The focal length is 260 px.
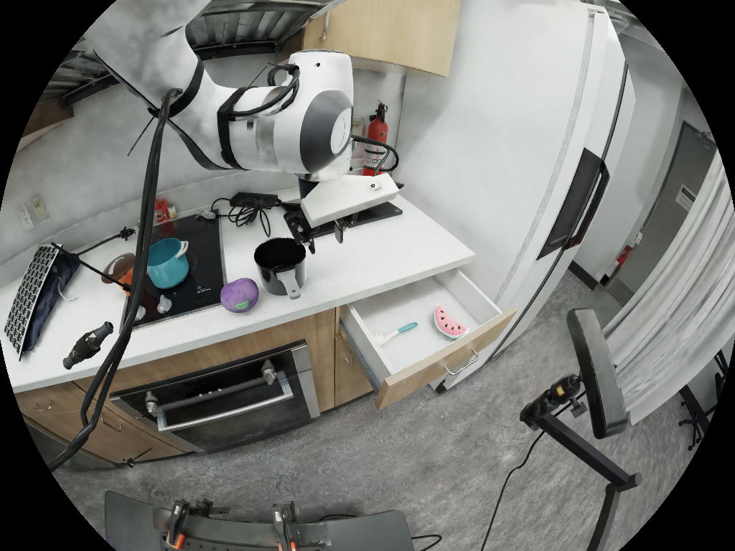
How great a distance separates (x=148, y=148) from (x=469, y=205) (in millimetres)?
1132

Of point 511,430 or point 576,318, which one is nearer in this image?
point 576,318

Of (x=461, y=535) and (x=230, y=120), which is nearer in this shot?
(x=230, y=120)

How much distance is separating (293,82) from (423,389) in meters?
1.426

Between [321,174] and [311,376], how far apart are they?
59.6cm

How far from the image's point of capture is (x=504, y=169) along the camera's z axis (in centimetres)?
64.1

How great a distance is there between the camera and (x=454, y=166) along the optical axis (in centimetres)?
80.5

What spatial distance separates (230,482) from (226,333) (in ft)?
3.124

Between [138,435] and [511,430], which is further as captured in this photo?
[511,430]

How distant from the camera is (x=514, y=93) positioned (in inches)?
20.08

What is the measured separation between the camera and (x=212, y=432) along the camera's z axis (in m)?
0.683

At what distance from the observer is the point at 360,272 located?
62.6 cm

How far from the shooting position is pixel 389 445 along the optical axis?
1.049 meters

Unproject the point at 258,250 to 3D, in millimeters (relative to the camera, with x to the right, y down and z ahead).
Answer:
(-241, -56, 529)

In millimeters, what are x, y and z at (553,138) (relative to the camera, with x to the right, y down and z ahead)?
(477, -351, 473)

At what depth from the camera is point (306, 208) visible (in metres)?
0.303

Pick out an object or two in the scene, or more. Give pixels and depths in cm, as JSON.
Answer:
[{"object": "purple eggplant plush", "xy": [243, 290], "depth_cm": 46.1}, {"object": "black pot", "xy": [278, 265], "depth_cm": 60.6}, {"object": "oven door", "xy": [209, 417], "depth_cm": 54.4}, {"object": "tall white panel", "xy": [593, 146], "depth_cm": 44.6}, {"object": "teal pot", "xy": [169, 272], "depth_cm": 47.0}]

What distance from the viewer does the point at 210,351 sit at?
0.488 m
